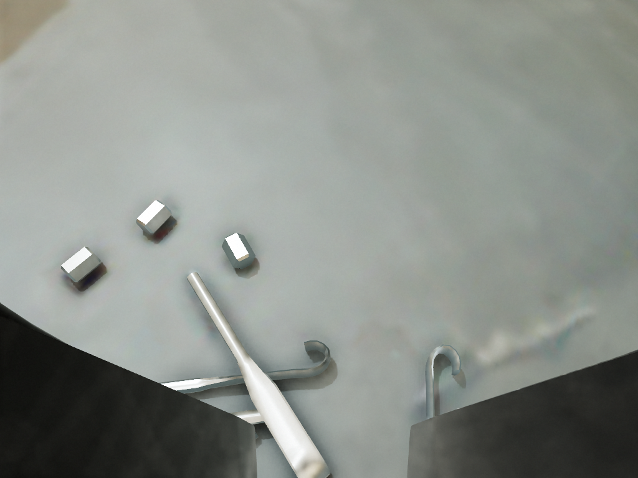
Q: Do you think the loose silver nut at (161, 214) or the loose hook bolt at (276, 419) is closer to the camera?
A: loose hook bolt
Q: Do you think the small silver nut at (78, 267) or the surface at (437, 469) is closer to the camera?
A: surface at (437, 469)
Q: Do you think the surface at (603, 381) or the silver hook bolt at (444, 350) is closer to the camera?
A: surface at (603, 381)
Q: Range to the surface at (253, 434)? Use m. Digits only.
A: 0.079
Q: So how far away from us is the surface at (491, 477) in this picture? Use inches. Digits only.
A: 1.8
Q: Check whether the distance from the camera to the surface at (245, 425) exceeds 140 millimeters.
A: No
